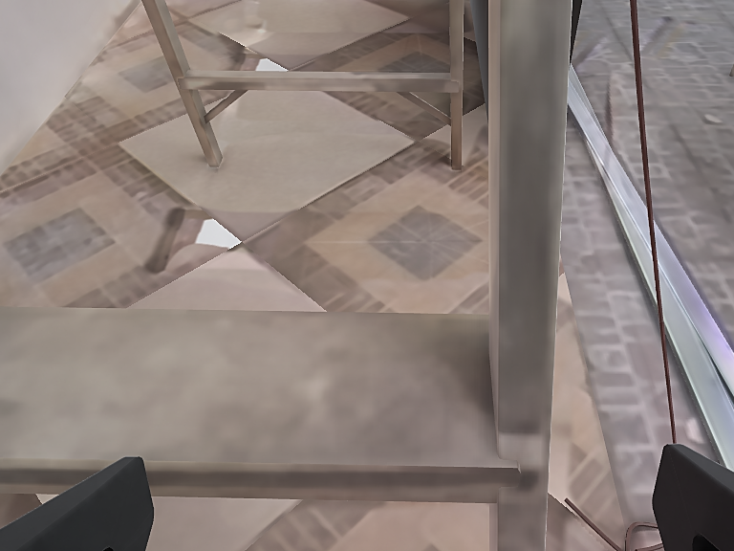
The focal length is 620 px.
(1) How far is the step ladder at (x=290, y=407) from me, looking through this camera? I need it in m. A rough figure will do.
Solution: 0.27 m
(2) How much distance separates the camera from the reddish-brown cord at (x=639, y=103)? I need it in m. A rough figure will do.
Solution: 0.33 m
(3) Give me the range from the camera to the silver channel at (x=690, y=302). I need it in m. A rough figure will do.
Solution: 0.86 m
(4) How do the spot at (x=635, y=407) and the spot at (x=458, y=436) compare, which is closer to the camera?
Solution: The spot at (x=458, y=436)
(5) How far is the spot at (x=452, y=14) from where the picture was taken? I need it in m. A rough figure will do.
Solution: 0.81 m
